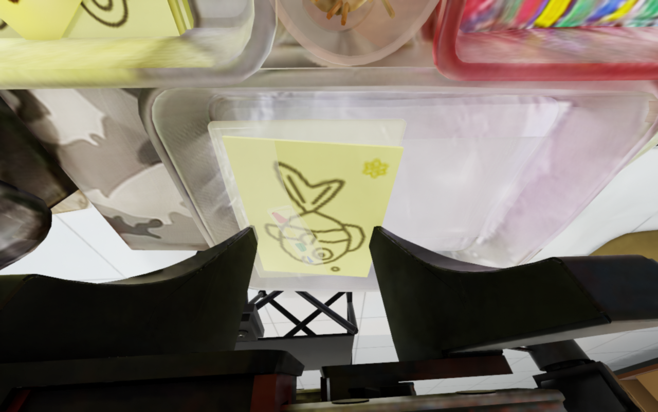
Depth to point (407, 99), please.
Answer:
Roughly 14.0 centimetres
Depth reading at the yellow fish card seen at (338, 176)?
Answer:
Roughly 11.2 centimetres
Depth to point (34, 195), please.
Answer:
Roughly 15.7 centimetres
